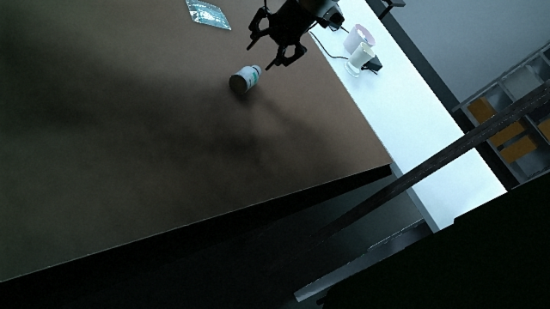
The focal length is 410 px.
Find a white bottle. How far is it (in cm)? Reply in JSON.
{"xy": [242, 77], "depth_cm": 90.8}
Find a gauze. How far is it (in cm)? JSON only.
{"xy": [205, 12], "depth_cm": 104.1}
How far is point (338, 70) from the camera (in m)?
1.367
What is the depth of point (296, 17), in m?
0.849
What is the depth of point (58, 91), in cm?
65.5
